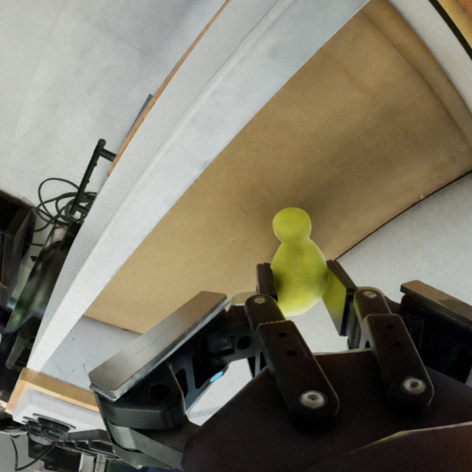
How far to the left or right of where the gripper is pointing is the stove knob at pixel (56, 432) in meters?
Answer:
Left by 0.209 m.
Give the up/down error between the gripper's forward axis and the stove knob at pixel (56, 432), measured in the wrist camera view. Give it in meters.
Answer:
Down by 0.207 m.
How far is it, along the gripper's heading, from the fingertips to the stove knob at pixel (56, 432) in meters?
Answer:
0.050 m.
